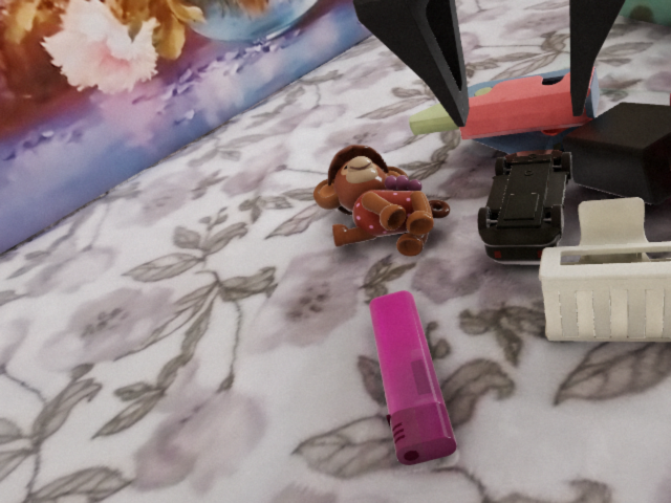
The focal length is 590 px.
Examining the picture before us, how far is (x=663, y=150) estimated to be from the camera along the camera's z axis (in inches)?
9.99

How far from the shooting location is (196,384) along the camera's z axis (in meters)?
0.267

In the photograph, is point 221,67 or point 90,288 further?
point 221,67

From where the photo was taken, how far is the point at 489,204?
272 millimetres

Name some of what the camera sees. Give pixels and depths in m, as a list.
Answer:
- black toy car [506,237]: 0.251 m
- magenta plastic lighter [395,311]: 0.252 m

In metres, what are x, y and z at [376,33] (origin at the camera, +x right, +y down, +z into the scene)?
(0.015, -0.078, 0.212)

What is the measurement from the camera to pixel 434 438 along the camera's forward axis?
0.642ft

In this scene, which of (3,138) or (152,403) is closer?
(152,403)

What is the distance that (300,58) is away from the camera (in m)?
0.578

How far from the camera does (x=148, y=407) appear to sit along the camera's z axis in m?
0.265

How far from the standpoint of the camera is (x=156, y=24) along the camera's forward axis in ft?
1.605

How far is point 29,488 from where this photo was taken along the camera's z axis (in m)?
0.245

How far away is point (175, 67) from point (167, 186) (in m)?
0.115

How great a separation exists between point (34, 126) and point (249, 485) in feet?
1.145

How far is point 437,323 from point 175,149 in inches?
13.21

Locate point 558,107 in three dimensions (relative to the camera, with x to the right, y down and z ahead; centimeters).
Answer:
(11.3, -7.3, 30.2)

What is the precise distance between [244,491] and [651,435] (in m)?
0.137

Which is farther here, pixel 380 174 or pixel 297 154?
pixel 297 154
